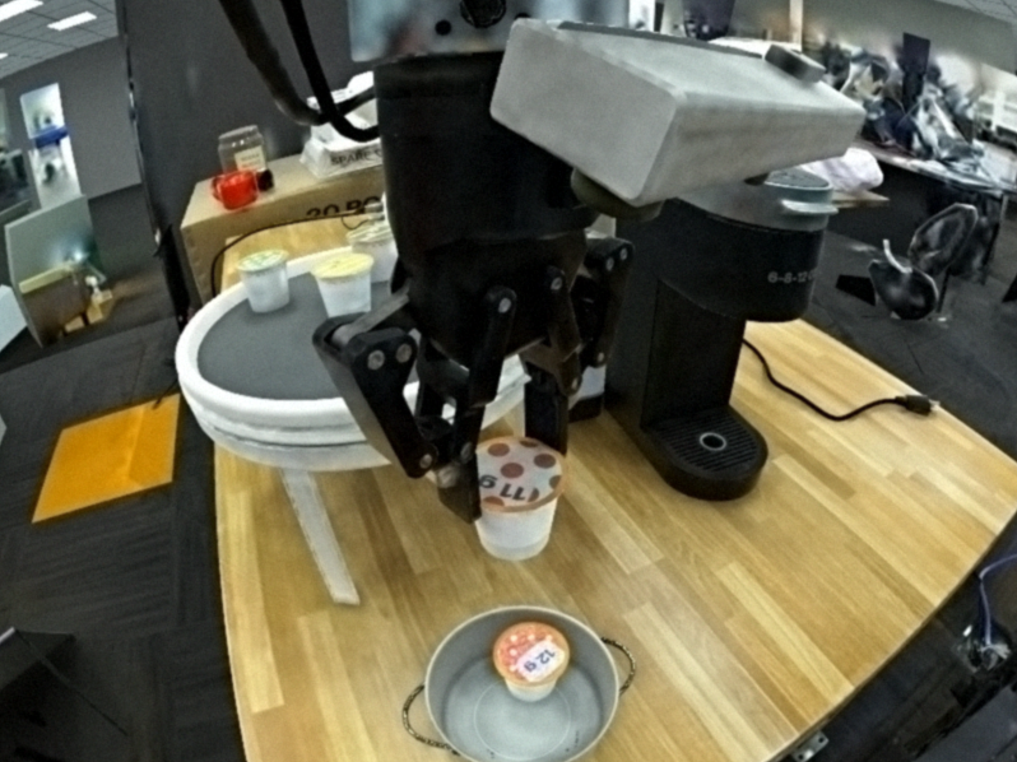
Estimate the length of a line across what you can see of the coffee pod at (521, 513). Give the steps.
Physical size: about 5.9 cm
Edges: (521, 437), (521, 559)
Size in pixels = 559 - 437 = 122 px
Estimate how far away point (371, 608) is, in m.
0.43
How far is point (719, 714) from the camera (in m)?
0.34
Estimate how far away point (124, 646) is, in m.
1.10
